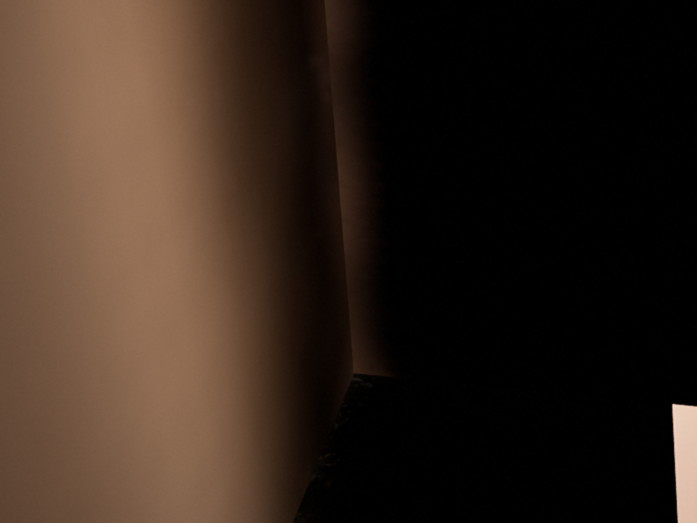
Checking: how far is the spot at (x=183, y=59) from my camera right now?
Roughly 32.6 in.
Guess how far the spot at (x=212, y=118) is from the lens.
Roughly 35.3 in from the viewpoint.
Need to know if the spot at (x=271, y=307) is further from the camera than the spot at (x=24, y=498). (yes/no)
Yes.
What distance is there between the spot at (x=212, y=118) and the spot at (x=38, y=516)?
That's roughly 15.4 in.
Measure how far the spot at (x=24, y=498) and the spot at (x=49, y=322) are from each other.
My estimate is 4.5 in.
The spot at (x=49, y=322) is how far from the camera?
25.8 in from the camera.
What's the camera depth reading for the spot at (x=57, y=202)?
Approximately 25.8 in.
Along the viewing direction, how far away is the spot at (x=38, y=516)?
It's roughly 26.0 in from the lens.
